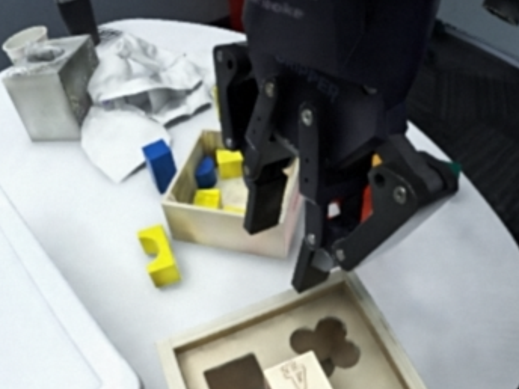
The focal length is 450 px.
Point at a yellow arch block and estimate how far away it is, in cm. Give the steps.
Location: (154, 240)
Edges: (148, 227), (167, 284)
Apparent size = √((167 − 148)² + (284 − 227)²) = 60 px
Real size ≈ 6.7 cm
Distance = focal length × real size / apparent size = 450 × 6.7 / 60 = 50.2 cm
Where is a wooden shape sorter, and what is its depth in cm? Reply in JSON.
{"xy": [218, 383], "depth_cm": 34.0}
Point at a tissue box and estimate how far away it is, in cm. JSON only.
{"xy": [44, 103], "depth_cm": 61.2}
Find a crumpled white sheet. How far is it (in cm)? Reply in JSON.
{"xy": [125, 127], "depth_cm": 62.1}
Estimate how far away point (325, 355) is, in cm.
37.7
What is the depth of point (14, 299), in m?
0.344
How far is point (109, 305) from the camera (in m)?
0.470
